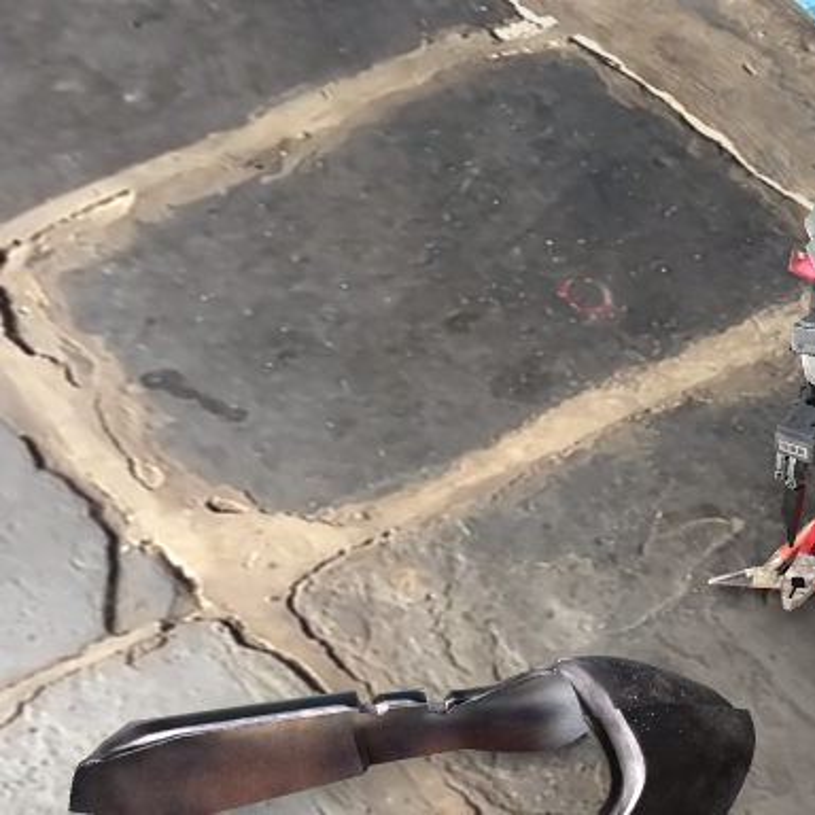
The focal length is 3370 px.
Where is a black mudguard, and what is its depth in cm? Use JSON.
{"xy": [699, 735], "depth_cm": 282.7}
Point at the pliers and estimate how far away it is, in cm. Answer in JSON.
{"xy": [796, 584], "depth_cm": 308.7}
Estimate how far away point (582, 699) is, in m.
2.846
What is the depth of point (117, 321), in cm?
348.9
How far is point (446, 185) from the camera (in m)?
3.635
